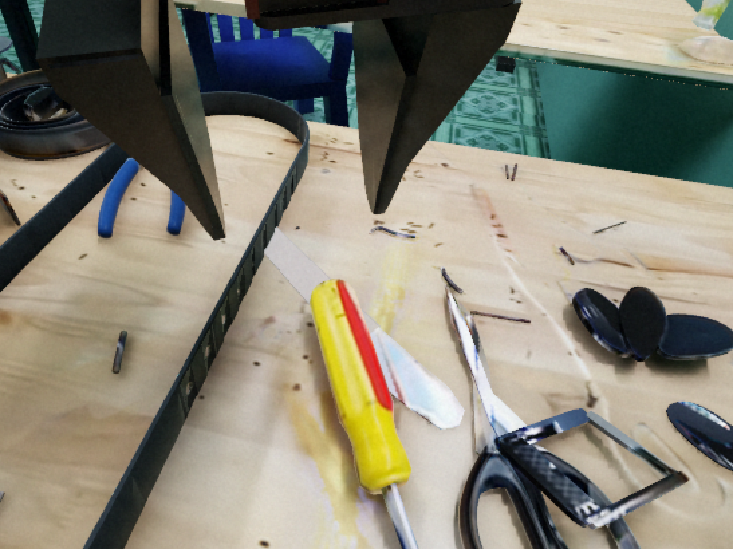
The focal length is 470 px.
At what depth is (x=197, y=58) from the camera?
1031 mm

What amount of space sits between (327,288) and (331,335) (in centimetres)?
2.9

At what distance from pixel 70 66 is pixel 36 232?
9.26 inches

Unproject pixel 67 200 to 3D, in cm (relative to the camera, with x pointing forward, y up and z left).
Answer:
(29.8, 5.1, 20.5)

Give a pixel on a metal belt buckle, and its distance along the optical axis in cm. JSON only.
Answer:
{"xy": [570, 497], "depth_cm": 20.2}

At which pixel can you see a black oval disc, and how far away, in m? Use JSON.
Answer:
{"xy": [649, 312], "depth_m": 0.291}

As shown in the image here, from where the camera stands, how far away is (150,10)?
111 mm

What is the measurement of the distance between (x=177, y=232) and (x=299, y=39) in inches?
50.26

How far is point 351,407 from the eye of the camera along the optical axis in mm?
211

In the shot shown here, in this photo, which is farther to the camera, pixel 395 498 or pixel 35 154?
pixel 35 154

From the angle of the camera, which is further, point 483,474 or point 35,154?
point 35,154

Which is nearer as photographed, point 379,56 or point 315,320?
point 379,56

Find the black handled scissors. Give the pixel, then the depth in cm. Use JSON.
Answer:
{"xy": [536, 522], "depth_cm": 20.5}

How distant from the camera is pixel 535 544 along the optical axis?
200mm

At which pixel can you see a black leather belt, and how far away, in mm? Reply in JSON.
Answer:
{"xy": [71, 200], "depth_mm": 302}

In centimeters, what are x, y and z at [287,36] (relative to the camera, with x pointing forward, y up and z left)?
(138.9, 71.7, 24.3)

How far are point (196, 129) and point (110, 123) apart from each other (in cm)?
3.0

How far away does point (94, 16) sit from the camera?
0.098 m

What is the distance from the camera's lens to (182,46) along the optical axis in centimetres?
13.7

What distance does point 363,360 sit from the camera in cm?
22.4

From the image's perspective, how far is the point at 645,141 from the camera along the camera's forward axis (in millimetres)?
953

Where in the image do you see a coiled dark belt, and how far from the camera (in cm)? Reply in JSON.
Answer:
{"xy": [26, 97], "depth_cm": 36.8}
